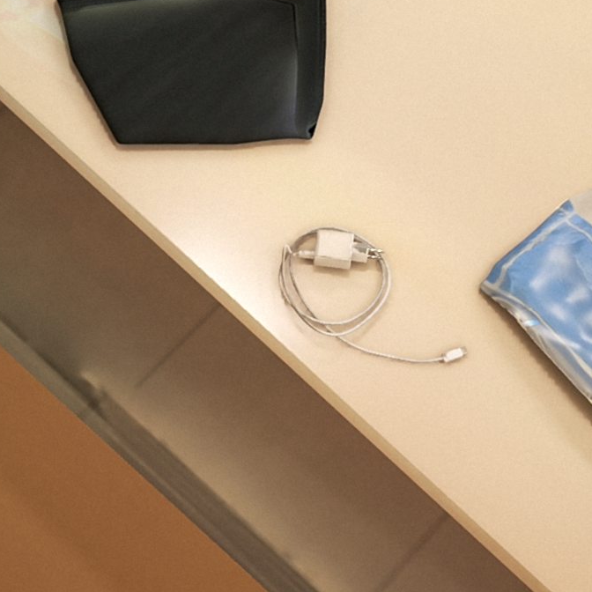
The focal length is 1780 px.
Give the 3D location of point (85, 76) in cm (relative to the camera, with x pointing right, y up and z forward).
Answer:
(-23.2, 24.2, 195.7)

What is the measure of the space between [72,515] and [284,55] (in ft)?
1.89

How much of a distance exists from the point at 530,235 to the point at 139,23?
49.5 centimetres

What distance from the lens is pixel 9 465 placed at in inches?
80.50

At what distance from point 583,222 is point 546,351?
0.563 feet

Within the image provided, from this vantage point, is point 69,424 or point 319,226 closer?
point 319,226

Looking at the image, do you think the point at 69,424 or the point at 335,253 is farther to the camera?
the point at 69,424

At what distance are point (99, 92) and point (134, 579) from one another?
549mm

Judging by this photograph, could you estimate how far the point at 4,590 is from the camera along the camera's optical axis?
1.99m

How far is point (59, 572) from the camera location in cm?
200.7

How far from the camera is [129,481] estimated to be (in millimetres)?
2053

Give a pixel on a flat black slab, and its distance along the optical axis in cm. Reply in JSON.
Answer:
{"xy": [166, 90], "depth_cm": 196.1}

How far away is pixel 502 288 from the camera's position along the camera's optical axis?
6.305 ft

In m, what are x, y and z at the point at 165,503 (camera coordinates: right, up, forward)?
(-0.151, -0.239, 2.048)

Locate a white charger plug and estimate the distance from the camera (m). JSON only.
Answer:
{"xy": [332, 250], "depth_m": 1.907}

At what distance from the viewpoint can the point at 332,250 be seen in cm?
190.7

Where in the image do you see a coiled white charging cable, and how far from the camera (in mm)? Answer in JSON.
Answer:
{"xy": [302, 254], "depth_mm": 1914}

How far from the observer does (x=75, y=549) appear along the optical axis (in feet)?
6.62

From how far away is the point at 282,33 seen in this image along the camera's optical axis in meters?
2.00
